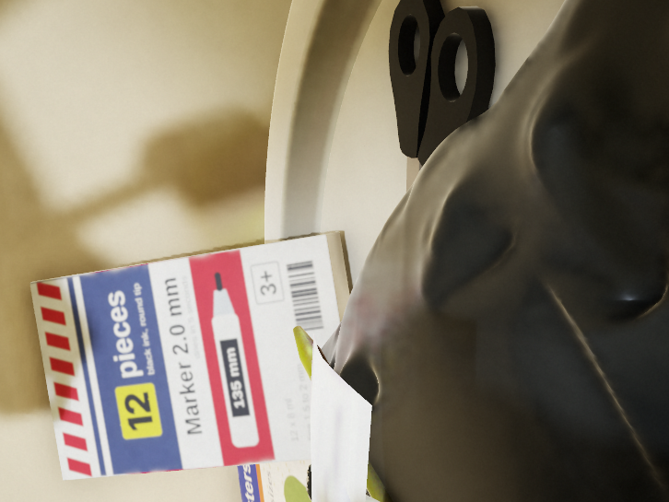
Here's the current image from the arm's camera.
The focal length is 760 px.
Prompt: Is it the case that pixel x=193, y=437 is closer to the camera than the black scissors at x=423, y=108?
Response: nope

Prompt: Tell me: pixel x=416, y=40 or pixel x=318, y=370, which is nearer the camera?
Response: pixel x=318, y=370

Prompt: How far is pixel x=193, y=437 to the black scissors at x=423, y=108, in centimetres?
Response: roughly 18.1 cm

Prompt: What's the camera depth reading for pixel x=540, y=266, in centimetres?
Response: roughly 13.1 cm

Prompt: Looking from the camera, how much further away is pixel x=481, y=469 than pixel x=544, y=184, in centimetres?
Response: roughly 2.6 cm

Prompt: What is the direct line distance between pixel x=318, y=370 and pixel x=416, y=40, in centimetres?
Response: roughly 15.7 cm

